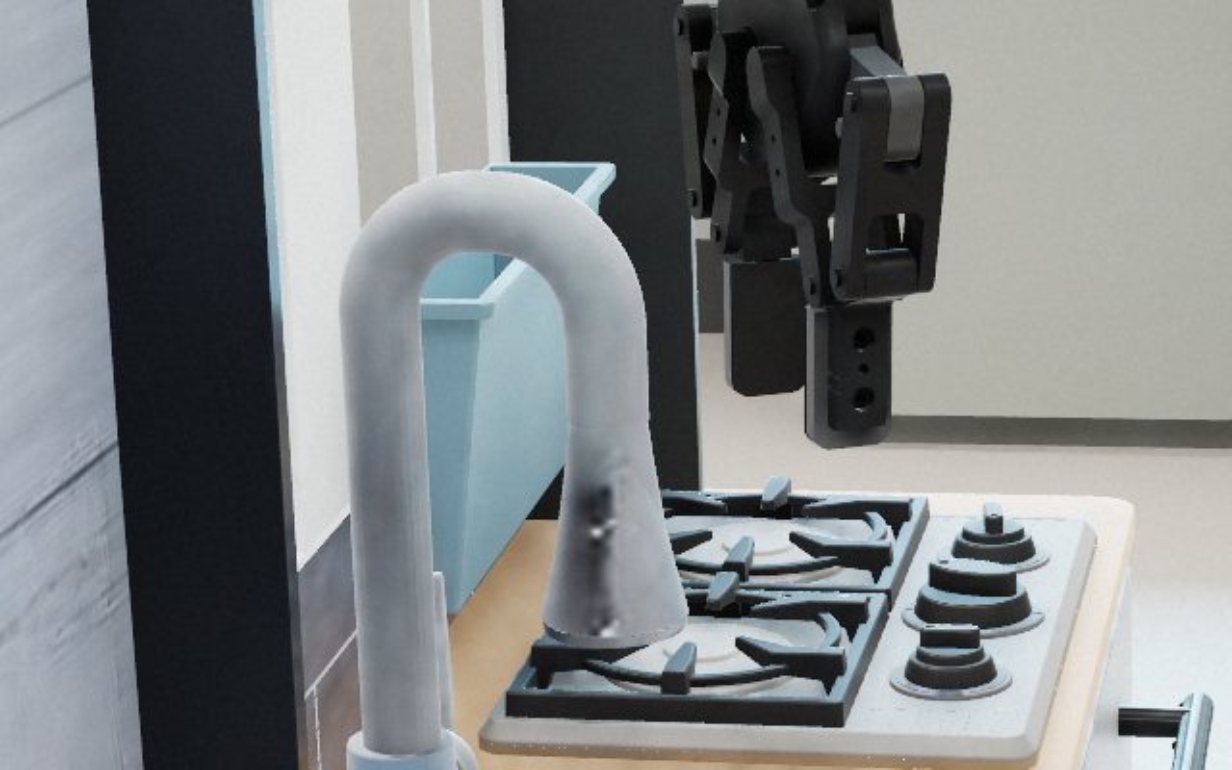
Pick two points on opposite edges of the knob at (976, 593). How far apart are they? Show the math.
Actual size ≈ 4.5 cm
Edge pixels: (920, 588), (1029, 599)
Size in the image = √((1029 - 920)² + (599 - 588)²) = 110 px
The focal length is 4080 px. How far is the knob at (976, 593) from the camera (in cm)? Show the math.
Depth = focal length · actual size / size in the image = 4080 · 4.5 / 110 = 166.9 cm
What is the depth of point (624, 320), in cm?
131.0
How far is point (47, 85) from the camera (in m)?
1.129
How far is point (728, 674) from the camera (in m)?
1.587
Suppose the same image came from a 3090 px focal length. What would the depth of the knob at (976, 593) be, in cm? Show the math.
Depth = focal length · actual size / size in the image = 3090 · 4.5 / 110 = 126.4 cm
